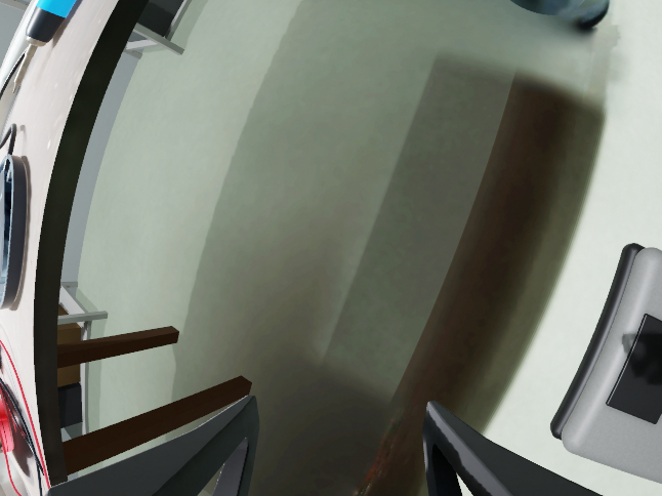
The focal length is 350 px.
How far forward until the jaws are level with the blue cordless screwdriver at pixel (49, 24)? [cm]
=> ~17.9 cm
How far forward until the jaws are level with the black power cord at pixel (12, 139)? [cm]
=> ~15.9 cm
How far forward until the jaws are level with the spot at pixel (4, 259)? [cm]
=> ~10.7 cm
How far forward until the jaws are level with the spot at pixel (48, 22)? [cm]
=> ~17.7 cm
